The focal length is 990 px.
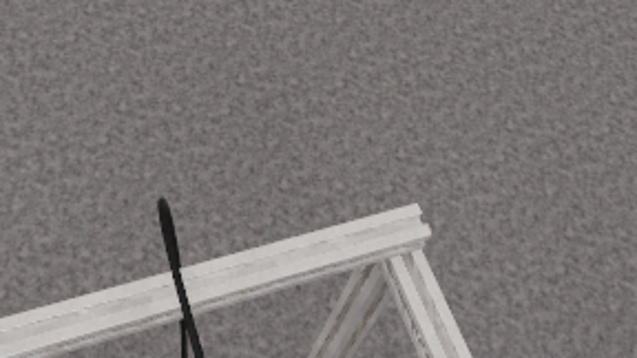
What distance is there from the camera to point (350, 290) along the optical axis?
0.634 metres

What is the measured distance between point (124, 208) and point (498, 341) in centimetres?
45.9

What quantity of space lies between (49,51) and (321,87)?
357 mm

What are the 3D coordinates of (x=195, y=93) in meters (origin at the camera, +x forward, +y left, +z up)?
(1.262, 0.158, 0.109)

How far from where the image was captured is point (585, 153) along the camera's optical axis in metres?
1.326

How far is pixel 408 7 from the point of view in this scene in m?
1.391

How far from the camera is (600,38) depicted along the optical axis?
4.674ft

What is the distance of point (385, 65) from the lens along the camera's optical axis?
1337 millimetres

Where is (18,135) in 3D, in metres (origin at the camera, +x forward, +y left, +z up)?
(1.189, 0.366, 0.052)

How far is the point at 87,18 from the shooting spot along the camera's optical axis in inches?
50.68

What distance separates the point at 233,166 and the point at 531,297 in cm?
38.7

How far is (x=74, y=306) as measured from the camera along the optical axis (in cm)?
49.2

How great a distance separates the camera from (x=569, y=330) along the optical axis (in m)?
1.202

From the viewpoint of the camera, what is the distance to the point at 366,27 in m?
1.361

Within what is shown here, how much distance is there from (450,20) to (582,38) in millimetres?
190

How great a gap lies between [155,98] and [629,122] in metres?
0.630

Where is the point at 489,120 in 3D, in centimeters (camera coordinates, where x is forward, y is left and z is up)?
(132.4, -22.3, 7.8)

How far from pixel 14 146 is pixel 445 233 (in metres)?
0.534
